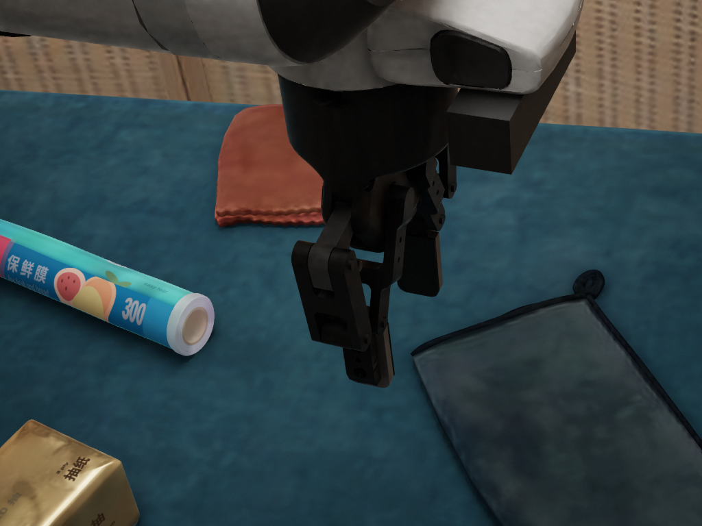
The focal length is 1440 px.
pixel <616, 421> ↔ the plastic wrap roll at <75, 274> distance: 452mm.
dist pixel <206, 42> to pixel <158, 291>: 695mm.
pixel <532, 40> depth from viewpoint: 534mm.
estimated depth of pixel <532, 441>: 1014mm.
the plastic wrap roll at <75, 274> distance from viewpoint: 1171mm.
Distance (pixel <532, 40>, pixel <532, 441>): 527mm.
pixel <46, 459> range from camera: 984mm.
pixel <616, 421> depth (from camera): 1019mm.
